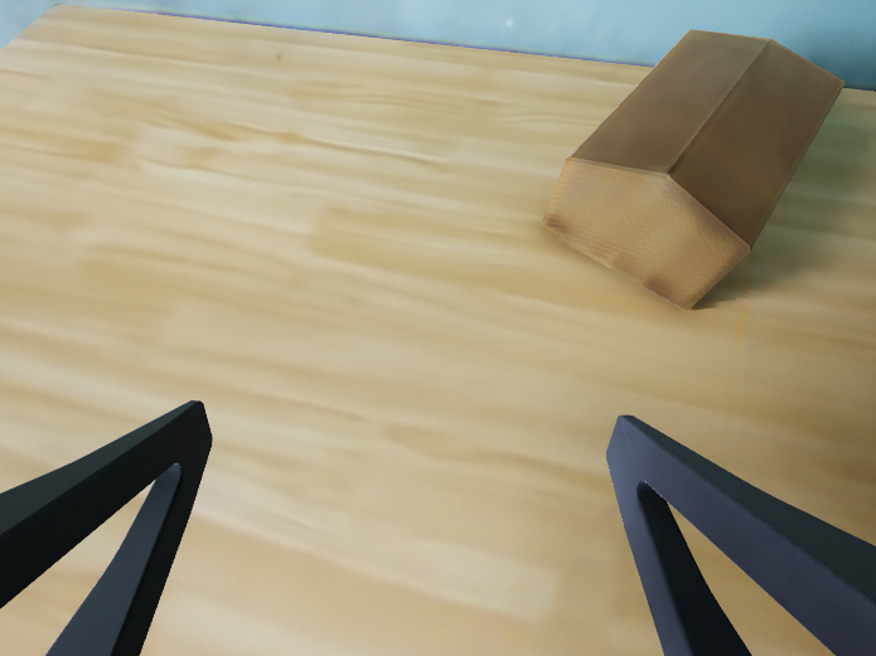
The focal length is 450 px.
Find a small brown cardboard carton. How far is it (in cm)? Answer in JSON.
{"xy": [719, 149], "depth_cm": 20.0}
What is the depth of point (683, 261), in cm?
20.7
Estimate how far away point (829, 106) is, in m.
0.23
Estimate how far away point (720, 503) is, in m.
0.07
